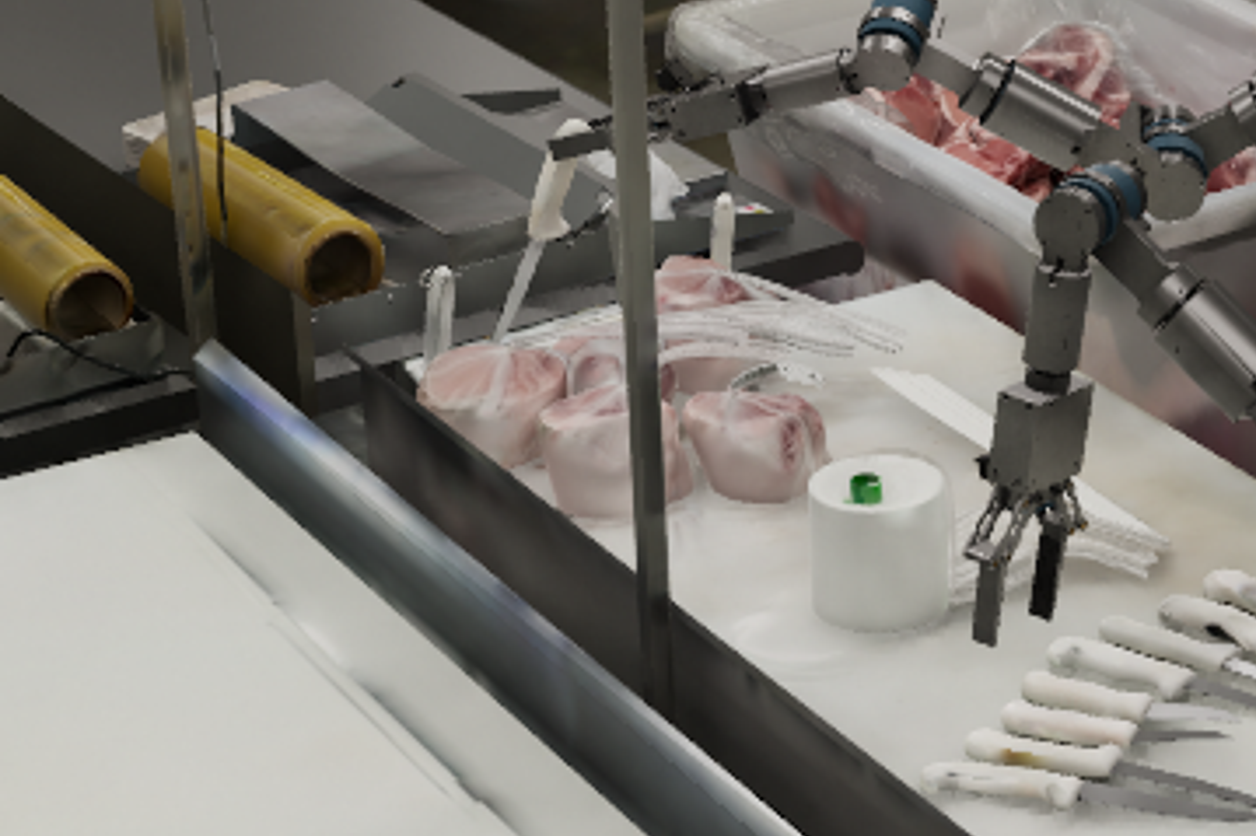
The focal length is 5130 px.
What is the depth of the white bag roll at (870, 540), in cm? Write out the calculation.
Actual size ≈ 13.1 cm
Edges: (809, 540), (955, 540)
Size in pixels = 955 − 809 = 146 px
Distance from the camera = focal length × actual size ÷ size in pixels = 5130 × 13.1 ÷ 146 = 460.3 cm
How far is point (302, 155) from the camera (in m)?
5.588
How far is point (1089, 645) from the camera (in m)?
4.478
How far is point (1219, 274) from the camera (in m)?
5.230
